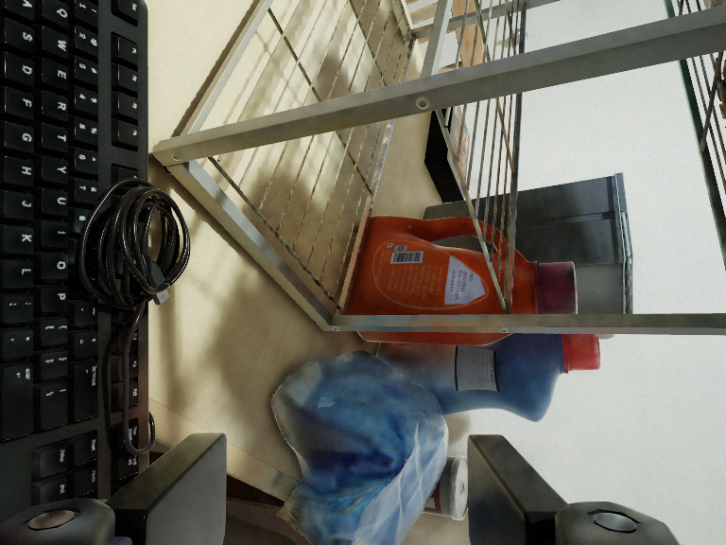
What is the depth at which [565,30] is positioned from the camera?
1402mm

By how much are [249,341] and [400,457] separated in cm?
18.7

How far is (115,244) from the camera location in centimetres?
31.3

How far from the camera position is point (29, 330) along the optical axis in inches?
10.38

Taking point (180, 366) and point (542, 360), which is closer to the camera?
point (180, 366)

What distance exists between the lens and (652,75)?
1.142m

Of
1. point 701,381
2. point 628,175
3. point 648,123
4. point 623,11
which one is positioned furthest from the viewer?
point 623,11

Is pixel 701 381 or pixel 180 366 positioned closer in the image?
pixel 180 366

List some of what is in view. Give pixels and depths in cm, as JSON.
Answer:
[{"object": "blue plastic bag", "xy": [382, 430], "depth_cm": 48.5}, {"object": "metal shoe rack", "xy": [463, 89], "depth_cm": 26.0}]

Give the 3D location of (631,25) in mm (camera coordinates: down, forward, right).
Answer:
(-681, 1296, 741)

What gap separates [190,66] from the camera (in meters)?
0.410

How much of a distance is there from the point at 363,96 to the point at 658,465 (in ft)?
2.191

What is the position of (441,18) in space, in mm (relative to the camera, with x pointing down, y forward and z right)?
(-168, 312, 52)

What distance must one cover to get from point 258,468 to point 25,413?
9.88 inches

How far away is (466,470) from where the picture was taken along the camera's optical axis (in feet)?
2.342

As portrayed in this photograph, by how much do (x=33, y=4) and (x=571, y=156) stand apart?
1055 mm

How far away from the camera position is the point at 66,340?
0.282m

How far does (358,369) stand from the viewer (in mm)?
539
